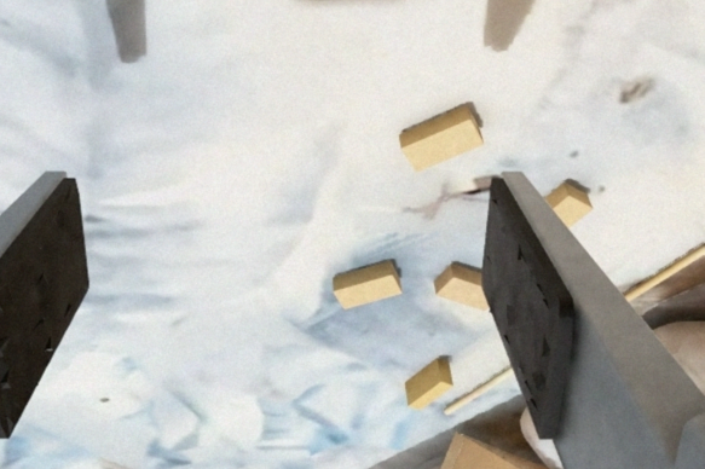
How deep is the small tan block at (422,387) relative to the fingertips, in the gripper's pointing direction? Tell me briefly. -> The small tan block at (422,387): 3.8 in.
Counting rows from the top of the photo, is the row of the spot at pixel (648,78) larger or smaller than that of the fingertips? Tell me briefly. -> The row number is smaller for the spot at pixel (648,78).
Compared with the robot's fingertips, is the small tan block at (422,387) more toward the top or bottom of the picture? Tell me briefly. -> The small tan block at (422,387) is nearer the bottom of the picture than the robot's fingertips.
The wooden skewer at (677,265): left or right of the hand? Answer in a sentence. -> For the wooden skewer at (677,265), it's right.
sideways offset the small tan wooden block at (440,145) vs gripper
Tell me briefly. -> 1.5 in right or so.
